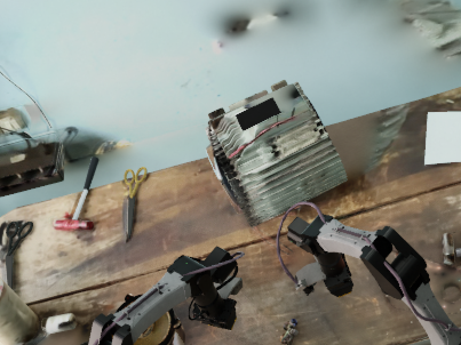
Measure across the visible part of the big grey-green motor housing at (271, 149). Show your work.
Real size ≈ 31.3 cm
Endpoints: (217, 177), (323, 124)
Size in the image = √((323 - 217)² + (177 - 124)²) = 119 px
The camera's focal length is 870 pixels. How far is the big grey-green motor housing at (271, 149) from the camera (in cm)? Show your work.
Distance = focal length · real size / size in the image = 870 · 31.3 / 119 = 228.8 cm
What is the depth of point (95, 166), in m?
2.724
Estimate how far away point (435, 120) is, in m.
2.546
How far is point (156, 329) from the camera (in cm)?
219.3
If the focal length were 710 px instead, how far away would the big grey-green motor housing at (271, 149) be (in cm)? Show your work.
Distance = focal length · real size / size in the image = 710 · 31.3 / 119 = 186.7 cm
